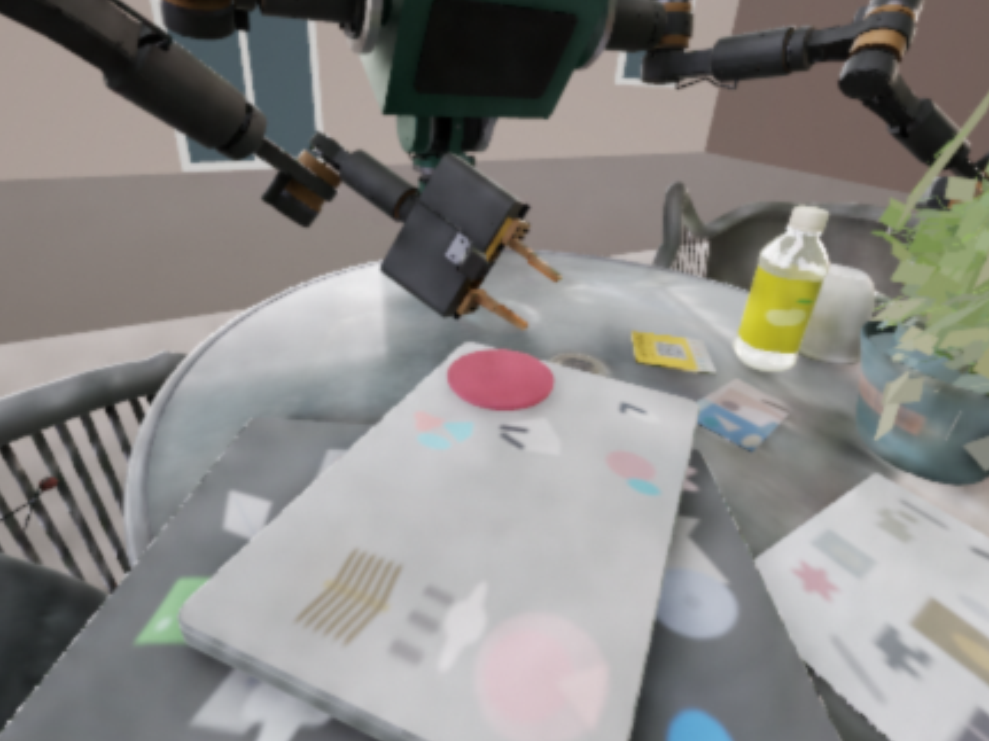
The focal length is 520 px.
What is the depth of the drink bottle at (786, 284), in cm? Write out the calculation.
Physical span ~ 15.1 cm
Edge pixels: (758, 369), (804, 232)
Span in the image = sqrt((804 - 758)**2 + (369 - 232)**2) = 145 px
Distance from the camera = focal length * physical span / span in the image = 520 * 15.1 / 145 = 54.2 cm
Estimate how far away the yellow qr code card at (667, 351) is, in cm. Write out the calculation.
Physical span ~ 8.8 cm
Edge pixels: (633, 346), (711, 358)
Span in the image = sqrt((711 - 633)**2 + (358 - 346)**2) = 79 px
Distance from the camera = focal length * physical span / span in the image = 520 * 8.8 / 79 = 57.9 cm
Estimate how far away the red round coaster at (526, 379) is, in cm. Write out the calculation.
Physical span ~ 9.0 cm
Edge pixels: (447, 379), (555, 379)
Span in the image = 555 - 447 = 108 px
Distance from the camera = focal length * physical span / span in the image = 520 * 9.0 / 108 = 43.3 cm
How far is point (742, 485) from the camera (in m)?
0.412
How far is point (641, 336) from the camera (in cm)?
63.2
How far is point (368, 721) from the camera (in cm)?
21.2
